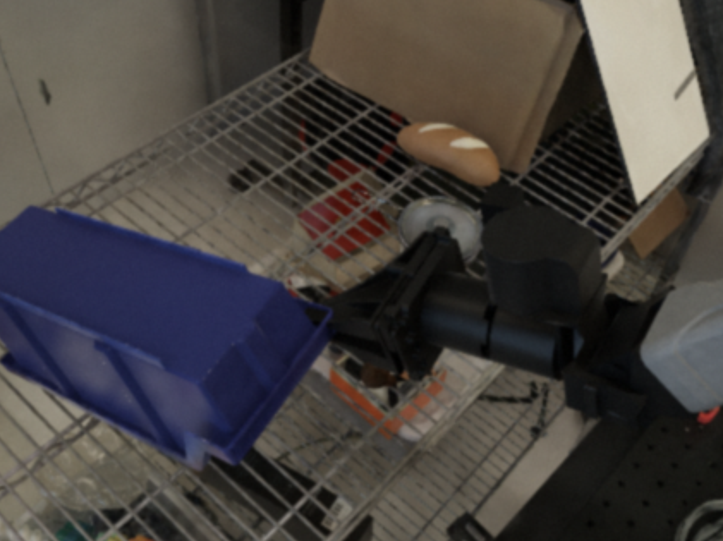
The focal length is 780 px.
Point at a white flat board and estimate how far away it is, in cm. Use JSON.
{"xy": [643, 100], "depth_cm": 97.2}
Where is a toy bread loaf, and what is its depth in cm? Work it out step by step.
Position in the image: (449, 146)
Edge pixels: (403, 128), (499, 171)
Size in pixels = √((499 - 403)² + (171 - 128)²) = 105 px
True size ≈ 13.8 cm
Depth = focal length · true size / size in pixels = 780 · 13.8 / 105 = 102.5 cm
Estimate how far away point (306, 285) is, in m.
1.28
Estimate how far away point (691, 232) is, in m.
1.62
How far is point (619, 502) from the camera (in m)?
0.69
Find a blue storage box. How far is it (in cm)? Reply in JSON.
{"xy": [172, 311], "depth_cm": 57.9}
